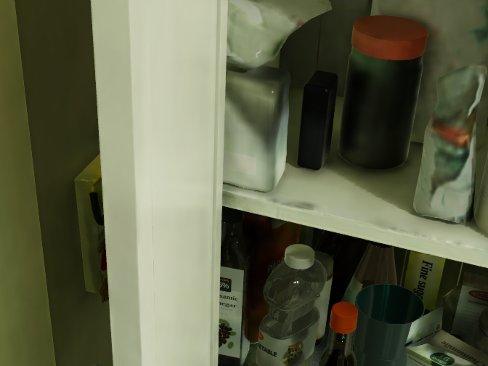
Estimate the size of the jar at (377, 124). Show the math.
Real size ~ 13.1 cm
Endpoints: (372, 169), (386, 59)
Apparent size = sqrt((386 - 372)**2 + (169 - 59)**2) = 111 px
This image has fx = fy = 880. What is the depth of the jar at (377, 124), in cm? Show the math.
Distance = focal length * real size / apparent size = 880 * 13.1 / 111 = 103.9 cm
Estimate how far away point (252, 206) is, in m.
0.977
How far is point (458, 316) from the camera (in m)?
1.190
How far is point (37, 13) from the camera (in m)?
0.650
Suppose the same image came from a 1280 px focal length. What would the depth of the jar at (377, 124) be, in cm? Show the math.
Distance = focal length * real size / apparent size = 1280 * 13.1 / 111 = 151.1 cm
